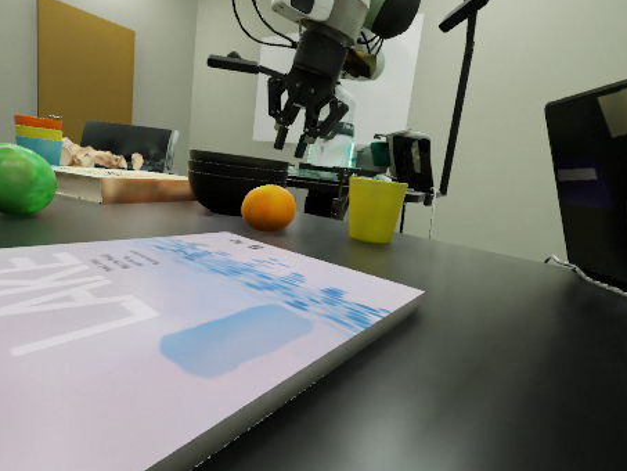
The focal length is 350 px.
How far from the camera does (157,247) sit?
26.6cm

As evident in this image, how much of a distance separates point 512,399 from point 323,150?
0.992 meters

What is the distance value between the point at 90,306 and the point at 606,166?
1.479 feet

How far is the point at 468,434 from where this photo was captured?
129 mm

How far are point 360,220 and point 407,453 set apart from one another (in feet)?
1.156

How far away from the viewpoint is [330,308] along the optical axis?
0.620ft

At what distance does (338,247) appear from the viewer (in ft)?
1.401

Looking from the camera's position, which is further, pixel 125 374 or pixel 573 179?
pixel 573 179

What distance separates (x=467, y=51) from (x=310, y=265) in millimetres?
1244

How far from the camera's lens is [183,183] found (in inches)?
26.11

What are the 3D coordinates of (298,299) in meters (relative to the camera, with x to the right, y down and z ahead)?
(-0.008, 0.036, 0.195)

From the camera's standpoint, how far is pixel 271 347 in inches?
5.59

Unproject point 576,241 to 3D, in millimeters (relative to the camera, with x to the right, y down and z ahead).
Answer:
(317, 8, 430)

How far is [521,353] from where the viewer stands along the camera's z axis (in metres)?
0.201

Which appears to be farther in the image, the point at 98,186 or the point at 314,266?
the point at 98,186

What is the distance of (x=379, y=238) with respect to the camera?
45.7 centimetres

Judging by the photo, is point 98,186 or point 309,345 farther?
point 98,186
